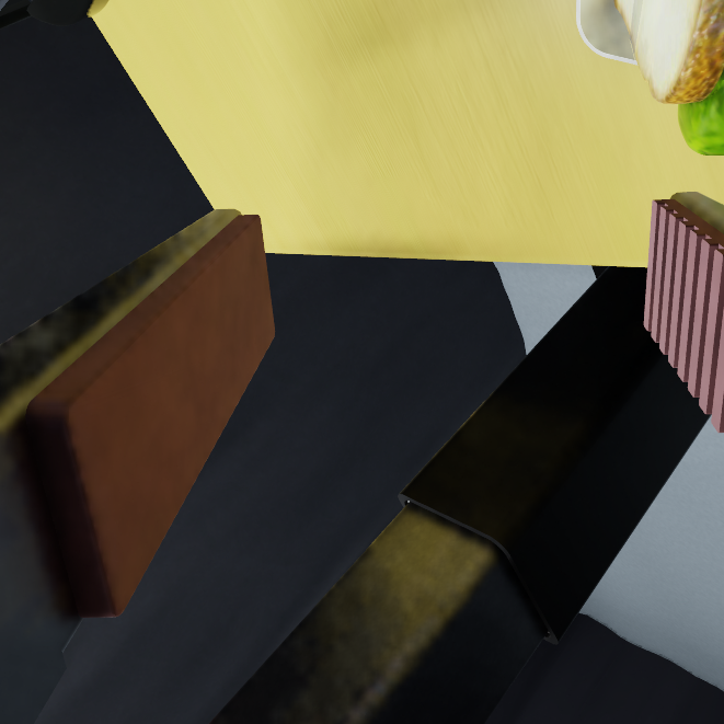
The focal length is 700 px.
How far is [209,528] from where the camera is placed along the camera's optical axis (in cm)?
150.8

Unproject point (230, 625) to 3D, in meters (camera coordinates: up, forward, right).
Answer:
(-0.553, 1.590, -0.271)

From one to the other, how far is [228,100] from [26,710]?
776 millimetres

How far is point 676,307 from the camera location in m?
0.087

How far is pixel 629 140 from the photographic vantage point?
41.7 centimetres

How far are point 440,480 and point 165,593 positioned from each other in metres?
1.005

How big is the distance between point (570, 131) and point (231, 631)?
1.417 m

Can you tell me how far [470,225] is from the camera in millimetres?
592

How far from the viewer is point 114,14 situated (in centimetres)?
81.8

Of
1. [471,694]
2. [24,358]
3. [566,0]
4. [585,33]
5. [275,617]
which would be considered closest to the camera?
[24,358]

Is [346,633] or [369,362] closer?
[346,633]

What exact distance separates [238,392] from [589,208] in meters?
0.441

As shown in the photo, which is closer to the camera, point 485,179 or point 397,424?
point 485,179

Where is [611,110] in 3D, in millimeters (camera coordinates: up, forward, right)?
(156, 411, 155)

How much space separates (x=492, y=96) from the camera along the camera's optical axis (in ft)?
1.561

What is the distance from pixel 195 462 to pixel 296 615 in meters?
1.732

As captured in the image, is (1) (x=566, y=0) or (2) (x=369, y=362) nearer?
(1) (x=566, y=0)

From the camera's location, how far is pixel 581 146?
447 mm

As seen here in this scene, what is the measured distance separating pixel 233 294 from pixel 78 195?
4.041ft

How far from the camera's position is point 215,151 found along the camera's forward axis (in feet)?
2.837

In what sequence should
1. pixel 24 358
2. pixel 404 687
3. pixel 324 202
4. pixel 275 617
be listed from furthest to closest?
pixel 275 617
pixel 324 202
pixel 404 687
pixel 24 358

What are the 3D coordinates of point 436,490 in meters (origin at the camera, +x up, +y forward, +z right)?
(-0.112, 0.632, 0.067)

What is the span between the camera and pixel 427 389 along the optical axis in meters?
1.802
